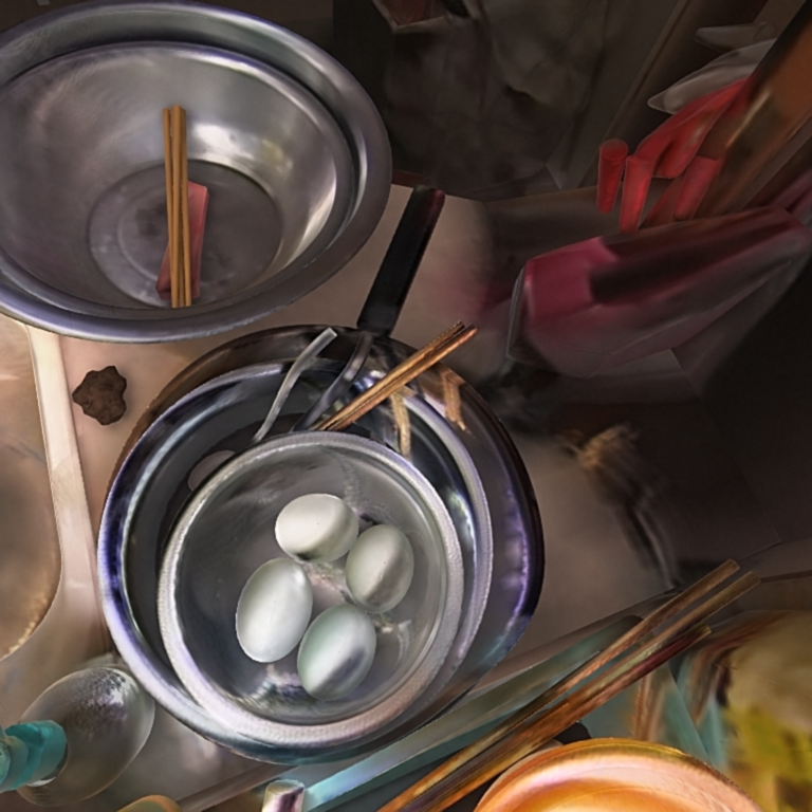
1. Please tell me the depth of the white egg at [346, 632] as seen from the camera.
329 mm.
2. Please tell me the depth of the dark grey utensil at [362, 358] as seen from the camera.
383 mm.
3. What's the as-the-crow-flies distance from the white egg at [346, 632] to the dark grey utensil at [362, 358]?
171 mm.
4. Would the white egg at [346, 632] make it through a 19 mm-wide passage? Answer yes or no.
No.
